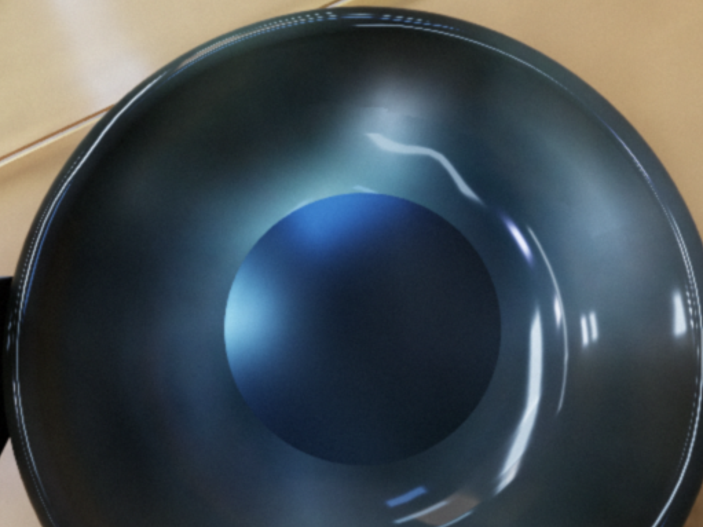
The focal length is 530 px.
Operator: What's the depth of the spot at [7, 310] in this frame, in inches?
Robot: Approx. 2.7 inches.
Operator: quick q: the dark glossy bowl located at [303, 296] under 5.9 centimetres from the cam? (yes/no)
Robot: No.
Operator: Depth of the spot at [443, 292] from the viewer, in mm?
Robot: Approx. 87 millimetres.
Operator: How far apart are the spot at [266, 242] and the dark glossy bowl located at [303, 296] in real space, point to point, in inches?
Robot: Approx. 0.4 inches.
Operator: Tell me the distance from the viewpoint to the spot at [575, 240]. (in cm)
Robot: Approx. 8.2 centimetres.
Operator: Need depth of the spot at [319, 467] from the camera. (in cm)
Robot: Approx. 8.4 centimetres.
